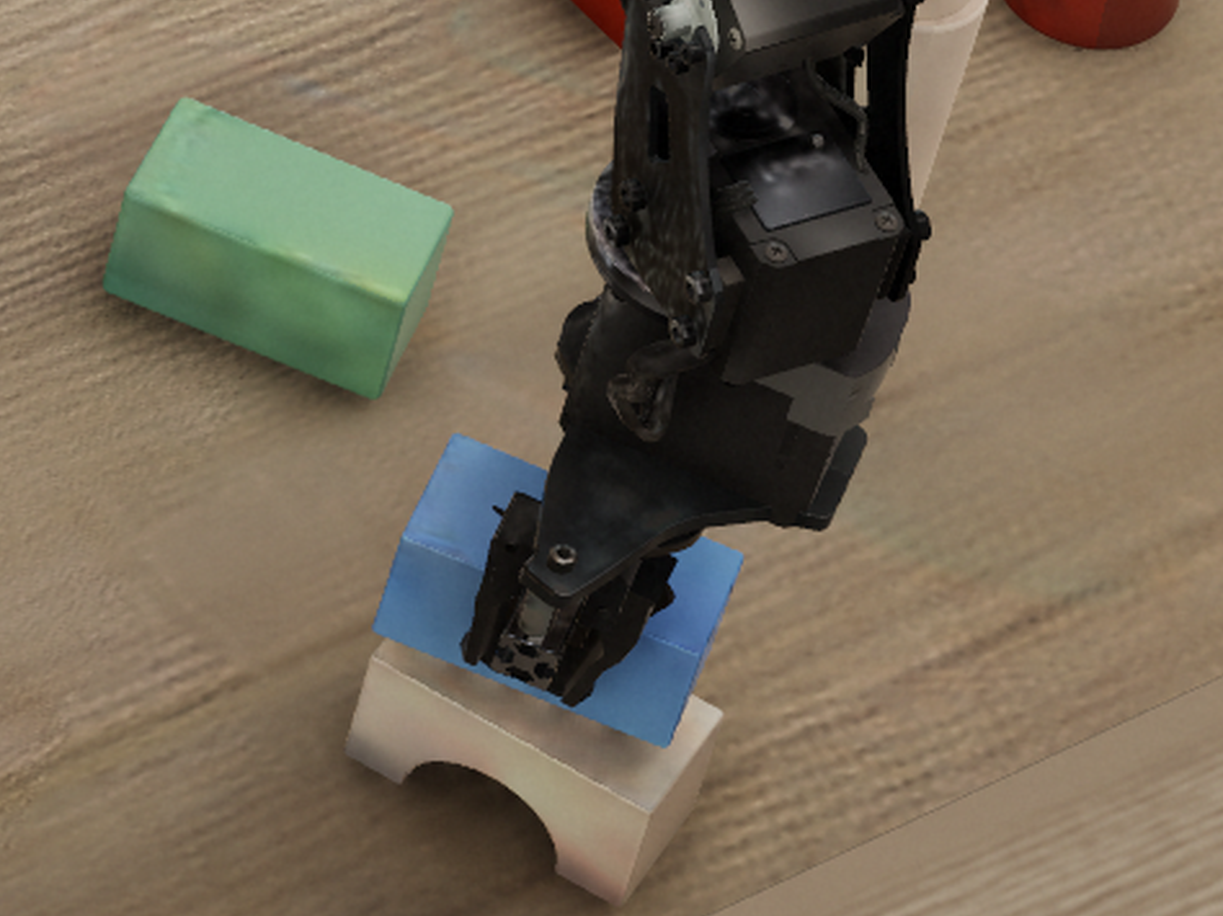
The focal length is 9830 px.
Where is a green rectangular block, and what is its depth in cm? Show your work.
Pixel: (212, 215)
Edges: (126, 186), (425, 309)
Size in pixels = sqrt((425 - 126)^2 + (309 - 186)^2) = 323 px
Physical size: about 6.3 cm
Depth = focal length * physical size / size in pixels = 9830 * 6.3 / 323 = 191.7 cm
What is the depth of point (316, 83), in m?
1.93
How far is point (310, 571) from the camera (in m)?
1.85
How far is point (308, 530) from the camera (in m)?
1.86
